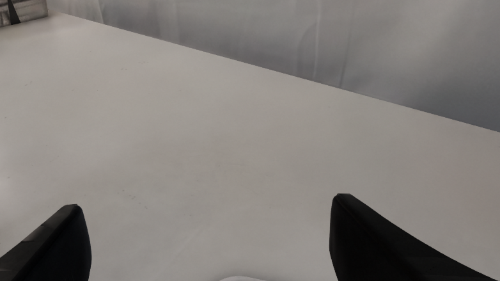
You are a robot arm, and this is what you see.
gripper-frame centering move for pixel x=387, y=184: right 0.207 meters; down 0.150 meters
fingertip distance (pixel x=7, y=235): 0.351 meters
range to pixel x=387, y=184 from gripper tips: 0.379 meters
